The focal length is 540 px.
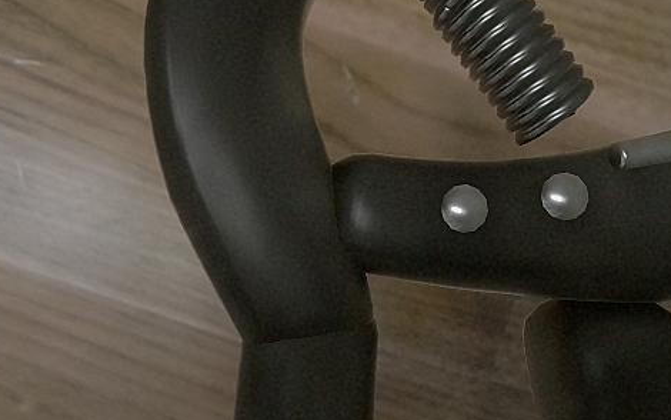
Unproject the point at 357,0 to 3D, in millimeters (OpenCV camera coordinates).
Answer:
(7, -69, 180)

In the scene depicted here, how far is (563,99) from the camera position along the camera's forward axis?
6.8cm

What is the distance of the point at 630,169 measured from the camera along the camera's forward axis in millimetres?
69

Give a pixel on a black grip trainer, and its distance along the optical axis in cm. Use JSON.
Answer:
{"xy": [234, 215], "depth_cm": 6.4}

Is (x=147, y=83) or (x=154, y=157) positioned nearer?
(x=147, y=83)

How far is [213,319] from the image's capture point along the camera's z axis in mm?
175

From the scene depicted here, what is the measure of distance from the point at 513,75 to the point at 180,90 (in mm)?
41

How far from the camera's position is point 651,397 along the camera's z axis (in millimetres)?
68

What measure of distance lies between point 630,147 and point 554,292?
1.9 centimetres

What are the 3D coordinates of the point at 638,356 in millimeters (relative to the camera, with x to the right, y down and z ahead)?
(36, 17, 68)

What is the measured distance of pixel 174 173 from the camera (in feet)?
0.212

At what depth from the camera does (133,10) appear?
0.571 feet

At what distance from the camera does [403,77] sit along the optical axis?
0.181 meters

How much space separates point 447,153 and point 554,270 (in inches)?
4.62

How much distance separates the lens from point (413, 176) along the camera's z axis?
66 mm

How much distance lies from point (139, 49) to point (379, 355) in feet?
0.416

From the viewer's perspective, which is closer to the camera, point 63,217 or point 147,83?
point 147,83
